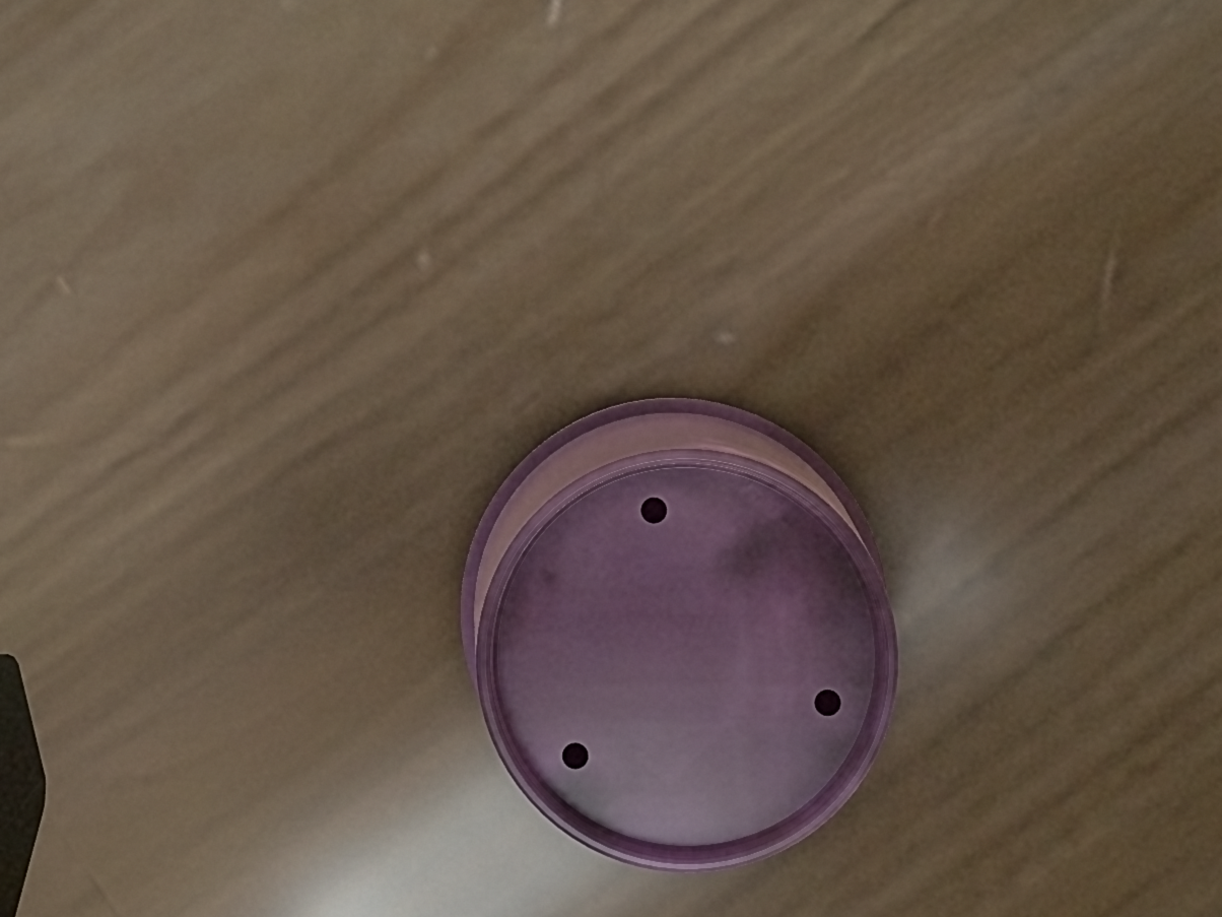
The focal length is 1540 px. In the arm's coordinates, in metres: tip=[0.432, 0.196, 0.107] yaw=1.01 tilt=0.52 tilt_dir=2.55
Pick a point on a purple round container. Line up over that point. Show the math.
Purple round container: at (738, 627)
Going straight down, the gripper lands at: (623, 596)
Error right in the picture ≈ 0.013 m
Error up in the picture ≈ -0.004 m
Picture right, in the arm's axes = (cos(yaw), sin(yaw)) = (cos(1.01), sin(1.01)) = (0.532, 0.847)
Picture up, in the arm's axes = (-sin(yaw), cos(yaw)) = (-0.847, 0.532)
Move = error right × picture right + error up × picture up = 0.013 × (0.532, 0.847) + (-0.004) × (-0.847, 0.532) = (0.010, 0.009) m
Goal = tip + move = (0.432, 0.196) + (0.010, 0.009) = (0.442, 0.205) m
Distance to move = √(0.010² + 0.009²) = 0.013 m
Already lined up (within 0.02 m)? 0.013 < 0.02, so yes
